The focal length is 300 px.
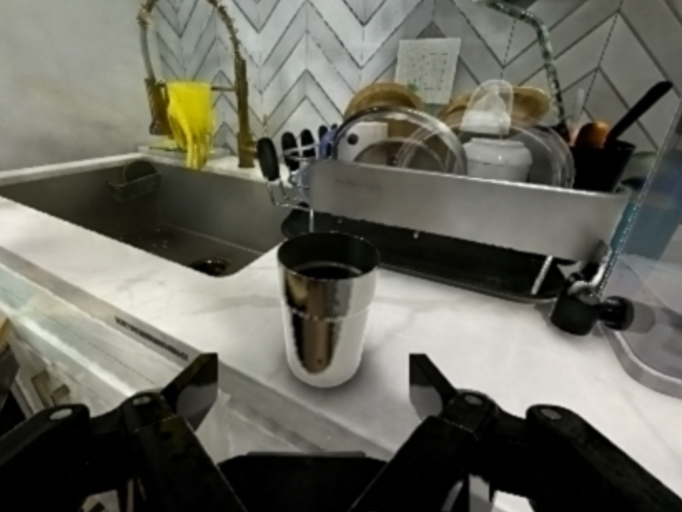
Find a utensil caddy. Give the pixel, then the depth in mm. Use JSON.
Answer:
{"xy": [596, 170], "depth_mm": 258}

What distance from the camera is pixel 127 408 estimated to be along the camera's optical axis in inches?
3.42

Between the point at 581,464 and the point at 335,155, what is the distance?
0.334m

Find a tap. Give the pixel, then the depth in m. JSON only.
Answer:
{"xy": [247, 140], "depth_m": 0.774}

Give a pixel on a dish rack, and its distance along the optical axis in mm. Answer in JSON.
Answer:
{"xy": [446, 248], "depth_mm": 424}

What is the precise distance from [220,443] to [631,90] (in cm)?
82.6

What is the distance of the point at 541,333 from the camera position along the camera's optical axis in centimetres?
29.9

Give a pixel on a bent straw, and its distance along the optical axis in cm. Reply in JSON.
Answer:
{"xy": [498, 4], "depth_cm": 28.2}

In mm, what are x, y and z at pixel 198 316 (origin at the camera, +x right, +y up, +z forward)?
(-135, -55, 280)

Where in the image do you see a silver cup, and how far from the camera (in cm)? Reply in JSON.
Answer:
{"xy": [315, 291], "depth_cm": 17.6}

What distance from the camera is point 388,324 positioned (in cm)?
29.2

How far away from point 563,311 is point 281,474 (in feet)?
1.010

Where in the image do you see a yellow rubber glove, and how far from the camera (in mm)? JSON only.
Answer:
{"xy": [185, 103], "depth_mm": 637}

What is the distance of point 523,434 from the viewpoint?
91mm

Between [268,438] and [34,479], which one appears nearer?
[34,479]

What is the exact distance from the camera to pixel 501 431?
92mm

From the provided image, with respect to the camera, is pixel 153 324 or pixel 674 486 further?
pixel 153 324

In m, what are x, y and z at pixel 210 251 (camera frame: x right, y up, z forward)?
(-0.390, 0.019, 0.866)

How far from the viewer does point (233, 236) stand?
876 mm

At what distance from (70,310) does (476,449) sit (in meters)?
0.482

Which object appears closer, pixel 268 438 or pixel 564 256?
pixel 268 438

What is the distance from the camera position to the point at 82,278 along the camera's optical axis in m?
0.317

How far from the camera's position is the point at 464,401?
3.78 inches
